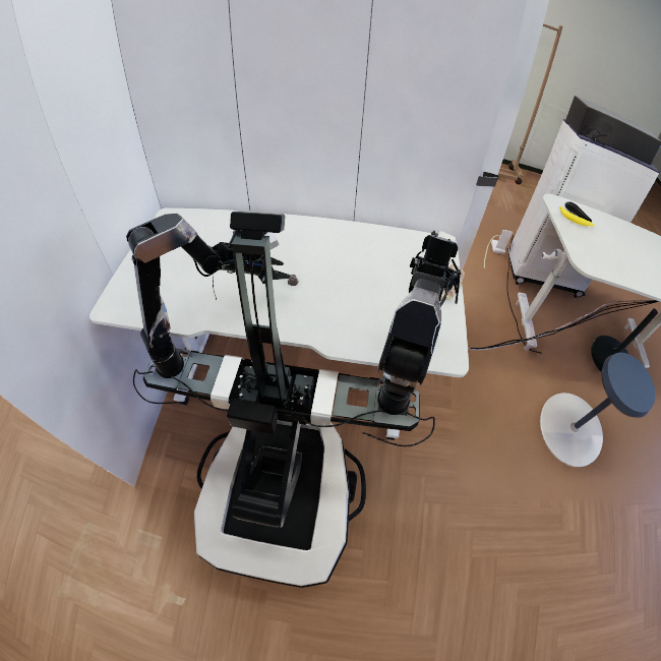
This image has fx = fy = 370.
From the lens, the spot at (391, 484) is about 1.51 metres away.
The actual distance between the spot at (391, 484) and the spot at (24, 508) is close to 1.83 metres.
Relative to the spot at (318, 124), the spot at (24, 508) is further back by 0.23 metres.
Depth-wise, of the spot at (121, 530) and the spot at (161, 6), the nearer is the spot at (161, 6).
From the spot at (121, 530) to the spot at (318, 124) it is 1.78 metres.
